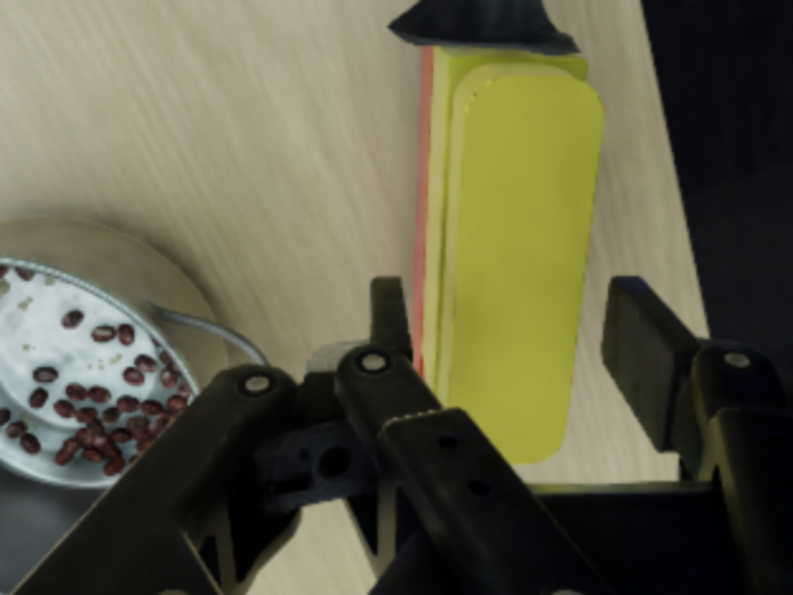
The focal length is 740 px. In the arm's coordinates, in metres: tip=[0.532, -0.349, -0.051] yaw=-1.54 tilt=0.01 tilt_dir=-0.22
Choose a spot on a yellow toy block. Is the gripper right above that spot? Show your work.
Yellow toy block: pixel (487, 62)
Where the gripper would land: (492, 286)
Gap right in the picture ≈ -0.004 m
Gap up in the picture ≈ 0.054 m
Picture right, in the arm's axes = (cos(yaw), sin(yaw)) = (cos(-1.54), sin(-1.54)) = (0.031, -1.000)
Picture up, in the arm's axes = (-sin(yaw), cos(yaw)) = (1.000, 0.031)
Move = gap right × picture right + gap up × picture up = -0.004 × (0.031, -1.000) + 0.054 × (1.000, 0.031) = (0.054, 0.006) m
New position = tip + move = (0.532, -0.349) + (0.054, 0.006) = (0.586, -0.343) m
Length of the move = √(0.054² + 0.006²) = 0.054 m
Lined up (within 0.02 m)? 0.054 ≥ 0.02, so no
